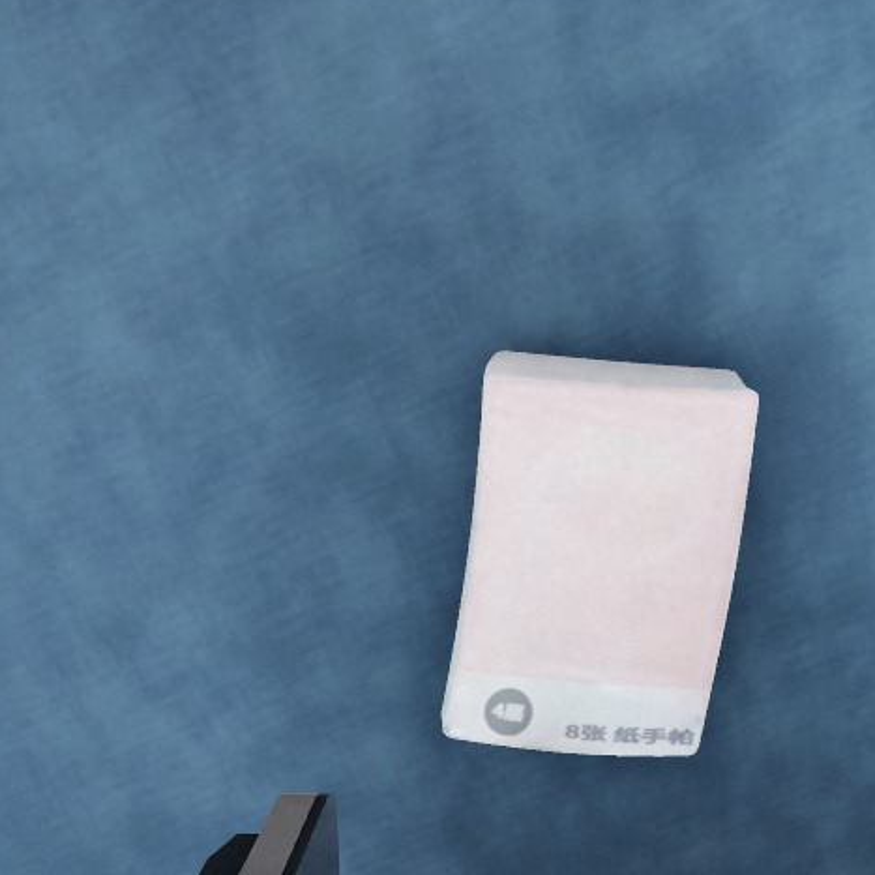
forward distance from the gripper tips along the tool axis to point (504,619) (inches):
2
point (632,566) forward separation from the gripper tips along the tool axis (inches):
2
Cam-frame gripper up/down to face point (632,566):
up
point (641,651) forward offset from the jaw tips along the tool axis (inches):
2
